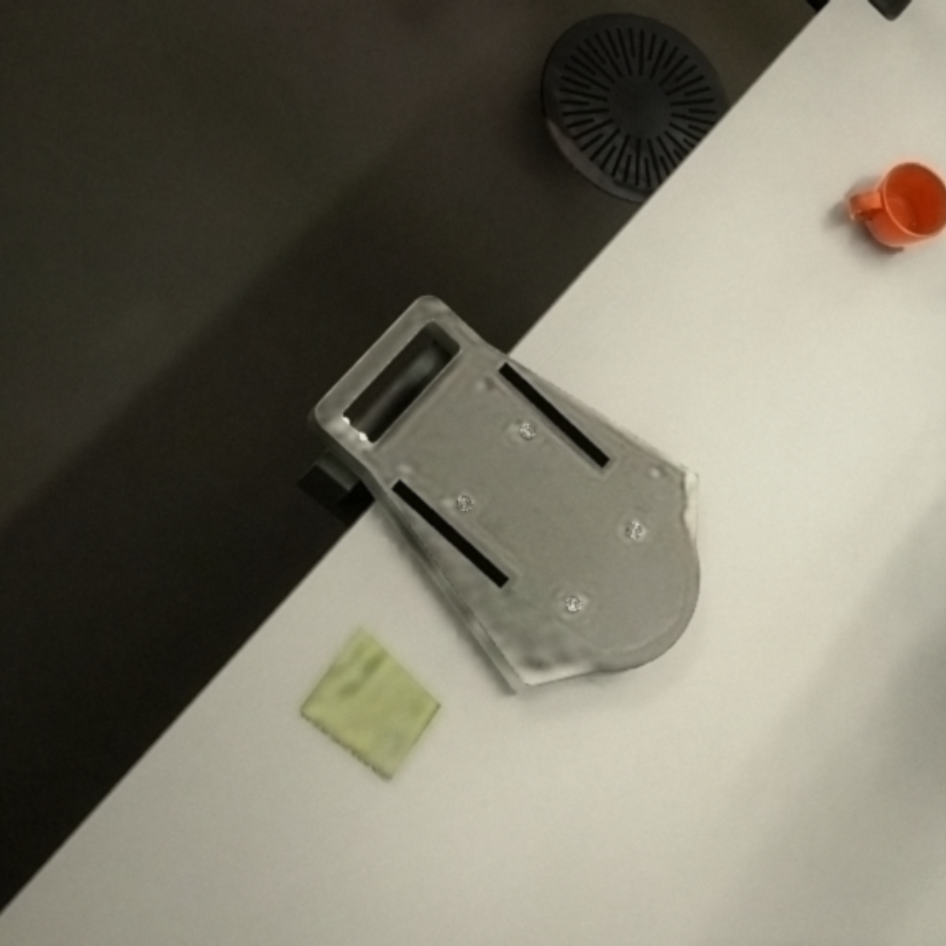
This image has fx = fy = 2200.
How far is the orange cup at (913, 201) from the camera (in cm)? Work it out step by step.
True span ≈ 6.6 cm
Opposite edges: (870, 232), (944, 181)
Apparent span = √((944 - 870)² + (232 - 181)²) = 90 px
Depth = focal length × true span / apparent span = 2200 × 6.6 / 90 = 161.3 cm
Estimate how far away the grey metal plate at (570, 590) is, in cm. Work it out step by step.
True span ≈ 27.8 cm
Opposite edges: (364, 354), (672, 645)
Apparent span = √((672 - 364)² + (645 - 354)²) = 424 px
Depth = focal length × true span / apparent span = 2200 × 27.8 / 424 = 144.2 cm
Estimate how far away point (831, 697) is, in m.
1.533
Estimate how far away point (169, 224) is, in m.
2.083
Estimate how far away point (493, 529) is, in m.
1.427
